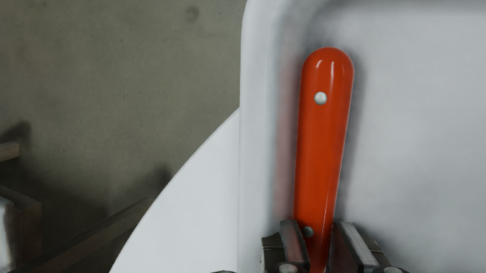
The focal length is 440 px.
Prompt: State whether point (193, 205) appears left or right of the gripper.
Response: Left.

Prompt: How far do the fingertips need to slide left or right to match up with point (175, 230)?
Response: 0.059 m to the left.

Prompt: wrist camera vertical offset from the gripper's centerline to point (193, 205)
Response: 0.002 m up.

Prompt: Where along the depth axis is point (193, 205), counting from the camera?
Response: 0.206 m.

Prompt: Estimate the distance between the camera and point (175, 230).
Response: 0.215 m.

